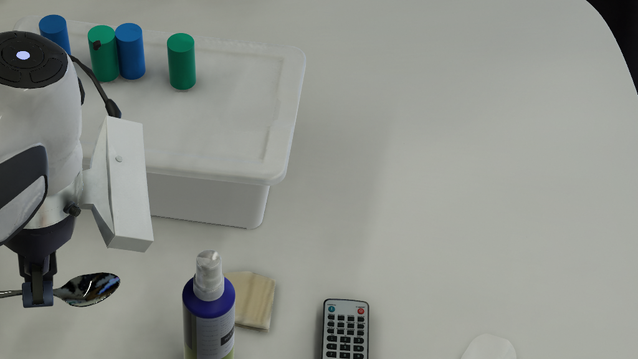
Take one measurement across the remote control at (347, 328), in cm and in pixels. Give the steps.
Physical span ~ 4.9 cm
Edge pixels: (322, 328), (368, 329)
Span in the image = sqrt((368 - 322)**2 + (329 - 328)**2) = 46 px
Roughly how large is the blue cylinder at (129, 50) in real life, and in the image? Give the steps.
Physical span ~ 6.5 cm
Edge pixels: (127, 23), (133, 79)
Span in the image = sqrt((133 - 127)**2 + (79 - 23)**2) = 56 px
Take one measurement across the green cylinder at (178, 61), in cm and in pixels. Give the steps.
Physical span ~ 2.9 cm
Edge pixels: (168, 62), (194, 60)
Span in the image = sqrt((194 - 168)**2 + (62 - 60)**2) = 26 px
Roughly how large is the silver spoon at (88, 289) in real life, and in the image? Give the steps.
Physical span ~ 6.4 cm
Edge pixels: (58, 297), (120, 281)
Span in the image = sqrt((120 - 58)**2 + (297 - 281)**2) = 64 px
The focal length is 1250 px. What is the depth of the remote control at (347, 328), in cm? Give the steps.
Distance from the camera = focal length * physical span / span in the image = 1250 * 4.9 / 46 = 133.2 cm
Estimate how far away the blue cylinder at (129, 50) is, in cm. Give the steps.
Distance from the camera = focal length * physical span / span in the image = 1250 * 6.5 / 56 = 145.1 cm
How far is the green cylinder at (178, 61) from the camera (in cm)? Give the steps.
Distance from the camera = focal length * physical span / span in the image = 1250 * 2.9 / 26 = 139.4 cm
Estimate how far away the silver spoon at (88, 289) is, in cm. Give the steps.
Distance from the camera = focal length * physical span / span in the image = 1250 * 6.4 / 64 = 125.0 cm
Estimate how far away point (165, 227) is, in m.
1.41
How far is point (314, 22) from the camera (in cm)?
164.5
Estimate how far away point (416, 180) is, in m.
1.48
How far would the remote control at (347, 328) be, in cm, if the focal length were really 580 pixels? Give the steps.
Distance from the camera = focal length * physical span / span in the image = 580 * 4.9 / 46 = 61.8 cm
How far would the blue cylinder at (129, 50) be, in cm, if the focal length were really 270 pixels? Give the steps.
Distance from the camera = focal length * physical span / span in the image = 270 * 6.5 / 56 = 31.3 cm
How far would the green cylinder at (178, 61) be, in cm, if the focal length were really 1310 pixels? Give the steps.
Distance from the camera = focal length * physical span / span in the image = 1310 * 2.9 / 26 = 146.1 cm
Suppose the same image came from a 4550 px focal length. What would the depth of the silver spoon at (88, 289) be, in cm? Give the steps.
Distance from the camera = focal length * physical span / span in the image = 4550 * 6.4 / 64 = 455.0 cm
